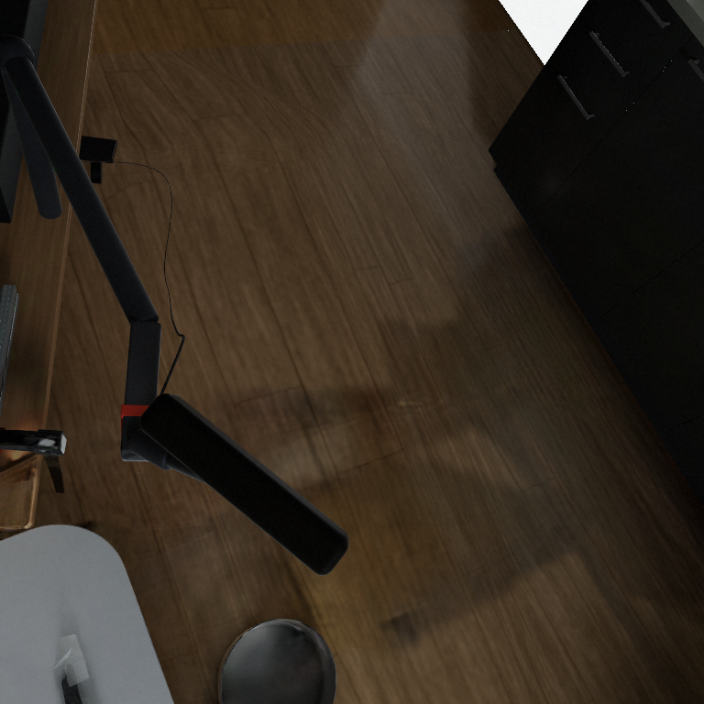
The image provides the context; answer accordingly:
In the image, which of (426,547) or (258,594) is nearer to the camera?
(258,594)

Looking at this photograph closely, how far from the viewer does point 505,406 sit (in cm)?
194.5

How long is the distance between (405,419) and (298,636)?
659mm

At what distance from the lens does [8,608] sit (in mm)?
746

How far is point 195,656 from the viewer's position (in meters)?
1.422

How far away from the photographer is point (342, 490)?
1.684 m

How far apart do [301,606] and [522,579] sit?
628mm

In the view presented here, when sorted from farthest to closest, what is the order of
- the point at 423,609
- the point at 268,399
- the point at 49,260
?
1. the point at 268,399
2. the point at 423,609
3. the point at 49,260

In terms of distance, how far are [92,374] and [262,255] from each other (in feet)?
2.050

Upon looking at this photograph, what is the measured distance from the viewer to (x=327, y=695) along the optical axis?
140.3cm

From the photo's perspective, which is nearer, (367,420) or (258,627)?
(258,627)

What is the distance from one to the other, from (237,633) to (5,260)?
39.51 inches

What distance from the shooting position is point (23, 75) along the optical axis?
0.695 metres

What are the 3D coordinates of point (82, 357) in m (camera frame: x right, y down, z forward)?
(-0.719, 0.013, 1.648)

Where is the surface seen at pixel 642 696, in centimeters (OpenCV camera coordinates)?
(78.1, 92.6, 166.5)

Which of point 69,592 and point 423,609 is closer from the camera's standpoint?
point 69,592

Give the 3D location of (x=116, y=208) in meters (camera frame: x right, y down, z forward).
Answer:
(-0.711, -0.434, 1.872)

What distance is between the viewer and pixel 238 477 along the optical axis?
1.425ft

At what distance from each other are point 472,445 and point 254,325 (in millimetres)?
742

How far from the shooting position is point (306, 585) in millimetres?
1554

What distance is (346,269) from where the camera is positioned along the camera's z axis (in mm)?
2006

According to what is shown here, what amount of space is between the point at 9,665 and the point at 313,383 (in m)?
1.147

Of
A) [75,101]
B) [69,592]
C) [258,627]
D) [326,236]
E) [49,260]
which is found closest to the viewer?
[69,592]
